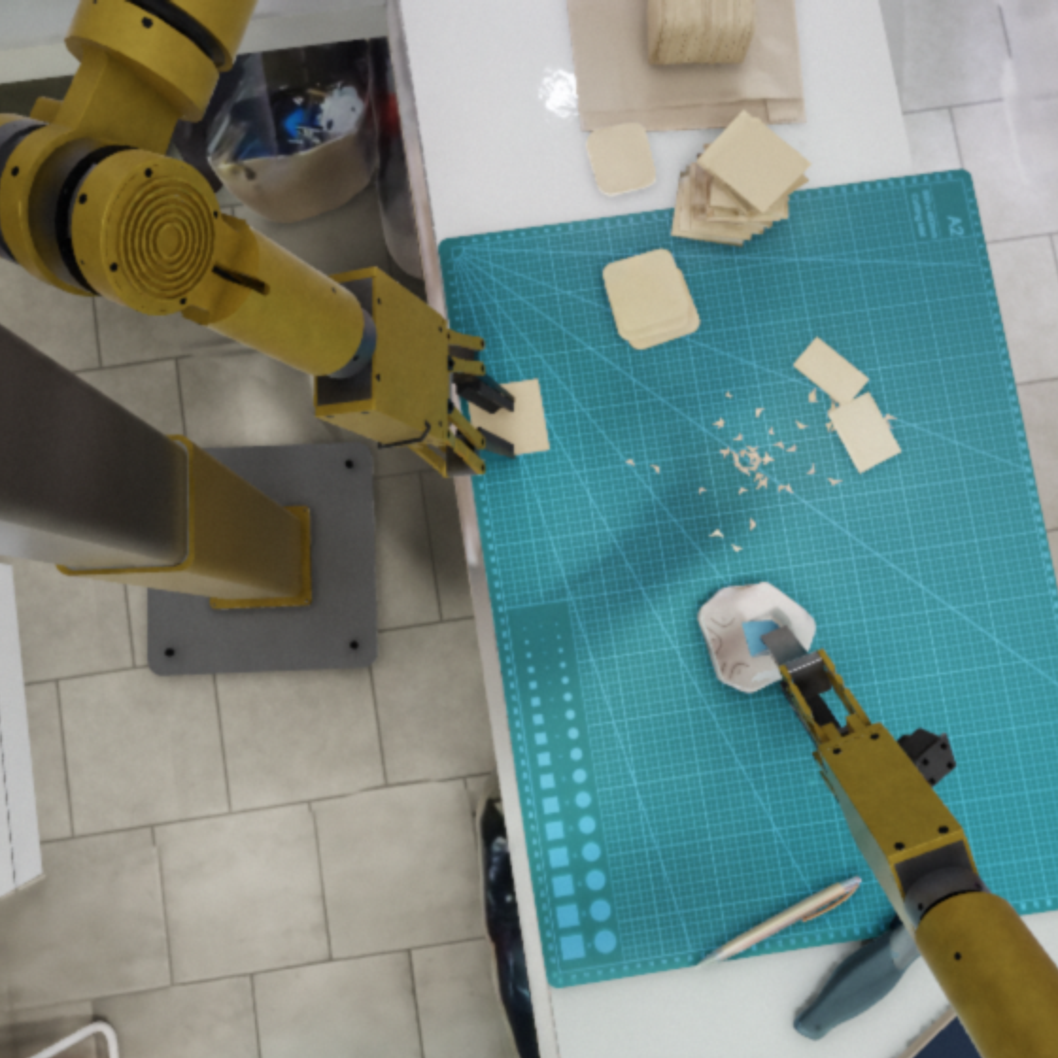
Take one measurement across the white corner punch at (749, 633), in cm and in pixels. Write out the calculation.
True size ≈ 7.8 cm
Edge pixels: (714, 669), (786, 597)
Size in the image = √((786 - 714)² + (669 - 597)²) = 102 px
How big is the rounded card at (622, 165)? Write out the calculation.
True size ≈ 5.8 cm
Edge pixels: (612, 126), (629, 191)
Size in the image = √((629 - 612)² + (191 - 126)²) = 67 px
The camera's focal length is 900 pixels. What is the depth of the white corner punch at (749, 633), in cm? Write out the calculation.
Distance from the camera = focal length · true size / size in the image = 900 · 7.8 / 102 = 68.8 cm
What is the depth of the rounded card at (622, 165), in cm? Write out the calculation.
Distance from the camera = focal length · true size / size in the image = 900 · 5.8 / 67 = 77.9 cm
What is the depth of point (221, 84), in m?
1.64
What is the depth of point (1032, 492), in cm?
72.6
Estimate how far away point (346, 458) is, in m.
1.78
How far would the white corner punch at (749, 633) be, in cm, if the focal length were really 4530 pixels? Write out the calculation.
Distance from the camera = focal length · true size / size in the image = 4530 · 7.8 / 102 = 346.4 cm
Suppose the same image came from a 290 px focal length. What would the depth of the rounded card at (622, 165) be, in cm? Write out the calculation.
Distance from the camera = focal length · true size / size in the image = 290 · 5.8 / 67 = 25.1 cm
